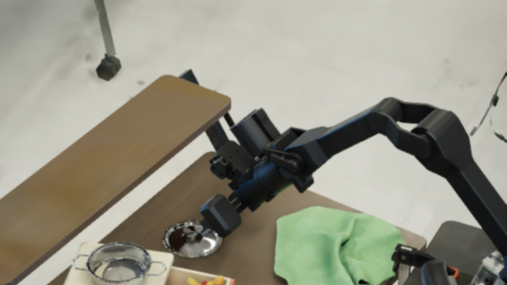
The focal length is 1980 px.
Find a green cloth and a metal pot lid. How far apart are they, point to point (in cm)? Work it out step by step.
Green cloth: pixel (352, 252), depth: about 326.0 cm
Metal pot lid: pixel (188, 240), depth: about 329.4 cm
Gap across the image: about 27.1 cm
Depth gap = 329.4 - 326.0 = 3.4 cm
Straight-line distance = sqrt(gap across the image^2 + depth gap^2) = sqrt(27.1^2 + 3.4^2) = 27.3 cm
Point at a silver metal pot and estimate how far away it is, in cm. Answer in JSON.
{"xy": [131, 261], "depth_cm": 307.4}
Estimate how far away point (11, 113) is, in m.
4.84
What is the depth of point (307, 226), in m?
3.33
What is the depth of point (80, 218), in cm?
313.5
